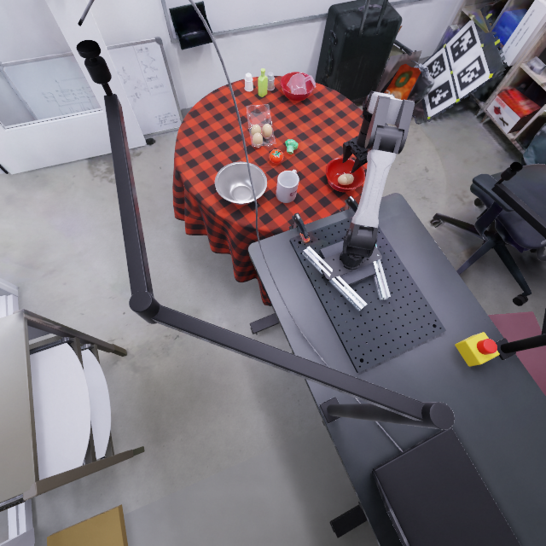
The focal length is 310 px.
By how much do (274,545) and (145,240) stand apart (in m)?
1.76

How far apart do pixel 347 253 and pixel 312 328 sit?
0.24 meters

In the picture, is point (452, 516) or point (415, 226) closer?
point (452, 516)

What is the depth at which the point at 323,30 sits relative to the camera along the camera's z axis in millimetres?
2186

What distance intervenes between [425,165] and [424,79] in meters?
0.60

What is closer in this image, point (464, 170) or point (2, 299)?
point (2, 299)

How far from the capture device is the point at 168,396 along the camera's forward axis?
5.259ft

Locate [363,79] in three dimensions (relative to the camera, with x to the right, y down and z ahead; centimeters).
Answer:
(69.3, -147.3, 233.4)

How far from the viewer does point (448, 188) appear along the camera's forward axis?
2256mm

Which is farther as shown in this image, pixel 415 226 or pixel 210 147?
pixel 210 147

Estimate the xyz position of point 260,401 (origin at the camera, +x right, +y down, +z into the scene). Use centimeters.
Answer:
(-6.5, 67.7, 161.4)

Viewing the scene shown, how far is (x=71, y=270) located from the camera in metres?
1.86

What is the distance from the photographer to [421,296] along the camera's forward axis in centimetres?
95.1

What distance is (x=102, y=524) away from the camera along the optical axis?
1.34m

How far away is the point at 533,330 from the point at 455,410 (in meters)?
0.86

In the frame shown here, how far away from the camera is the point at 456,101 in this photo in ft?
7.61

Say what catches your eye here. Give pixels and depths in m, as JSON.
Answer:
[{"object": "red bowl", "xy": [309, 85], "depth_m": 1.487}, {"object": "white mug", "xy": [284, 182], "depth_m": 1.233}, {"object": "clear egg carton", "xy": [258, 119], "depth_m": 1.395}]

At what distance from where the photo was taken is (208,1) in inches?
70.07
